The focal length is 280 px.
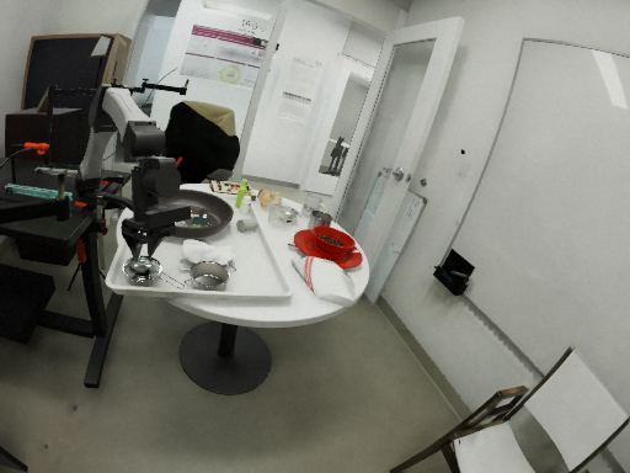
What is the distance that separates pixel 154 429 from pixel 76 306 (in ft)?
2.79

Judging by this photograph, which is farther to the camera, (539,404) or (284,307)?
(539,404)

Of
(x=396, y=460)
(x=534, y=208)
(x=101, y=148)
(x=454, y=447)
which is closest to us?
(x=101, y=148)

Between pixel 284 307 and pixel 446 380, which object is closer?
pixel 284 307

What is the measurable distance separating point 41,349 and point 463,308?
7.334 ft

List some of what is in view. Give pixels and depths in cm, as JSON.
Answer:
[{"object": "white cloth", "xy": [198, 250], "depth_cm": 66.0}, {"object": "armchair", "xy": [569, 416], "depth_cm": 57.9}, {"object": "red bowl", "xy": [336, 234], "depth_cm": 105.7}, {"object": "white towel", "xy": [335, 283], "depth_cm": 73.9}]

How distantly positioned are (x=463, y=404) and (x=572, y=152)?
1427mm

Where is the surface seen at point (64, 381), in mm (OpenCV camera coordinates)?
(-1099, 634, 734)

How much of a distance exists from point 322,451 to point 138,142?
1.26 metres

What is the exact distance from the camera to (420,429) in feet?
3.67

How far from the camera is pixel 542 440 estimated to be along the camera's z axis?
0.73 meters

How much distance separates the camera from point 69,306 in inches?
42.37

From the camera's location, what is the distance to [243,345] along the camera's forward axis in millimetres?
1340

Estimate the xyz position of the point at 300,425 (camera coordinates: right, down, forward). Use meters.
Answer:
(-0.063, 0.839, 1.030)

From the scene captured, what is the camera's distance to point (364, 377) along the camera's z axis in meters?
1.39

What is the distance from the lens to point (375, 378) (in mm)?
1397

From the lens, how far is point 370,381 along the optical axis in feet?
4.50

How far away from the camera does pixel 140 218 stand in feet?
1.52
